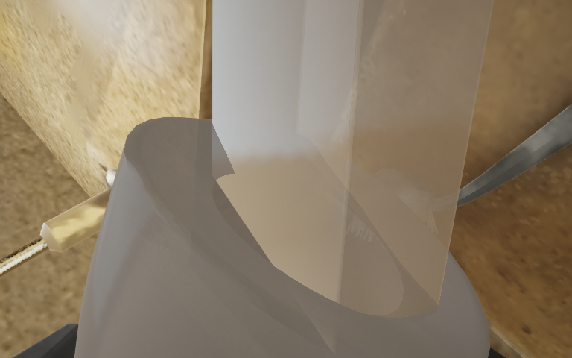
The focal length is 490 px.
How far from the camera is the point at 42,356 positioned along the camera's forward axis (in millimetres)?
91

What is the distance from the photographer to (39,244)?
32.9 cm

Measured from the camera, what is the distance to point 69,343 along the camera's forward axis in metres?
0.102

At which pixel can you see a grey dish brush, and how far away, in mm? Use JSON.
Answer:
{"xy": [558, 133], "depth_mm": 244}

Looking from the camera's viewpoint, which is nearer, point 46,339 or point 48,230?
point 46,339

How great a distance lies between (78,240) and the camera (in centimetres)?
34.1

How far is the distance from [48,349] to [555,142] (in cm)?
24.4

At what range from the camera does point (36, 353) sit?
92 mm

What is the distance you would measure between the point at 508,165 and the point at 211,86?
0.548 feet

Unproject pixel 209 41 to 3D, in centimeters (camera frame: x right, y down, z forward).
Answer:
(-3.2, -5.8, 20.7)

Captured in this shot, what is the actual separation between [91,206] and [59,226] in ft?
0.081

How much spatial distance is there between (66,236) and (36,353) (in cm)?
26.2

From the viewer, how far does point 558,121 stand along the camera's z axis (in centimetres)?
24.2

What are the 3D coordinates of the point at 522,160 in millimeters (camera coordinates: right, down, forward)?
(127, -10, 262)

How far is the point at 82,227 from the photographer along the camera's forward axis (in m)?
0.339

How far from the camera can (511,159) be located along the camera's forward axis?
0.874 feet

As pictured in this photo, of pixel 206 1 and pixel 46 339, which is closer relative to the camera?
pixel 46 339

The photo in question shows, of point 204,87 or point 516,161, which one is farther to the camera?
point 516,161
